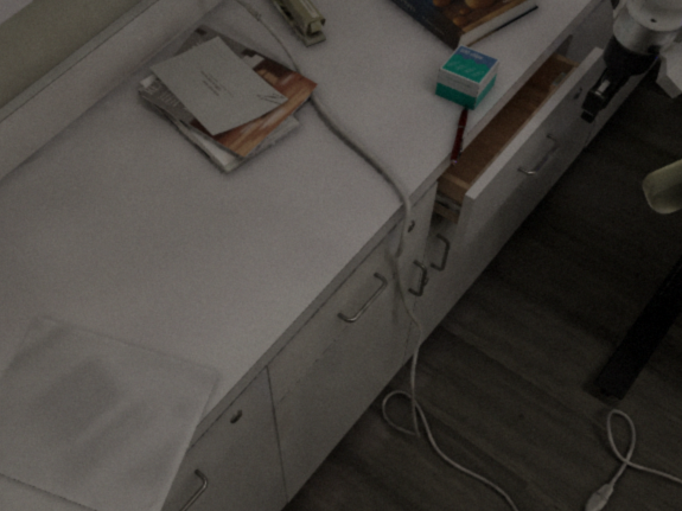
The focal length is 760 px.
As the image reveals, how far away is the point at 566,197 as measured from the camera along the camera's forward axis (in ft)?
7.727

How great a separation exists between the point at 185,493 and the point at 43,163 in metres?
0.619

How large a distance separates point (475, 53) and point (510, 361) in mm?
963

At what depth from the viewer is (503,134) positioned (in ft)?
5.014

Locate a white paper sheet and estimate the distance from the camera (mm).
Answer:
[89, 433], 997 mm

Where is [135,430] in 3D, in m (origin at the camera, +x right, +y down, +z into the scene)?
(-0.281, 0.241, 1.002)

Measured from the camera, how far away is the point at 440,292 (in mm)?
1804

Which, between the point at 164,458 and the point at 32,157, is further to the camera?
the point at 32,157

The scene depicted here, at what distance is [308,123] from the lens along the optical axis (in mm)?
1329

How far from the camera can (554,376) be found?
2.025m

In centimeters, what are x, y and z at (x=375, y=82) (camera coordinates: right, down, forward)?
(5.7, -30.8, 138.6)

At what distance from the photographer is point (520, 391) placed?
6.555 ft

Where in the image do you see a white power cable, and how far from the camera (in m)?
(598, 504), 1.815 m

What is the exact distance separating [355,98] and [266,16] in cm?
28.5

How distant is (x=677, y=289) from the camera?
1.947m

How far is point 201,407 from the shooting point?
1.024 meters

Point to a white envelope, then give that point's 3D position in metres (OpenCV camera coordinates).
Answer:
[221, 77], at (-0.216, -0.319, 1.354)

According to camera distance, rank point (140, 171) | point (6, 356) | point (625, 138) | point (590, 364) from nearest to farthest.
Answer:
1. point (6, 356)
2. point (140, 171)
3. point (590, 364)
4. point (625, 138)

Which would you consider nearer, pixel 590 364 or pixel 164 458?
pixel 164 458

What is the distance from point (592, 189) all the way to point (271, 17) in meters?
1.272
